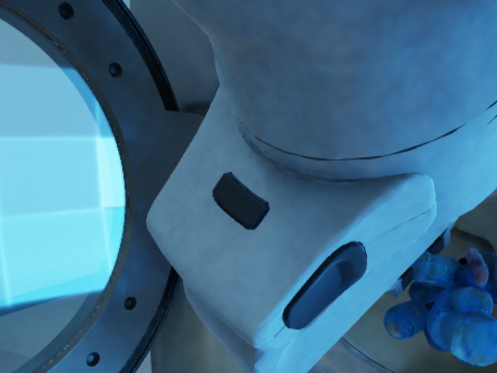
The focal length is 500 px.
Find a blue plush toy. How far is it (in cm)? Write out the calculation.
Position in the image: (440, 292)
Opposite edges: (436, 349), (488, 251)
Apparent span = √((488 − 436)² + (349 − 251)²) = 111 px
Real span ≈ 5.8 cm
Depth = focal length × real span / apparent span = 500 × 5.8 / 111 = 26.1 cm
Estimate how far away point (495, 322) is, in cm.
22.9
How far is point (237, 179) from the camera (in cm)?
15.5
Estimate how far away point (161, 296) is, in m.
0.269
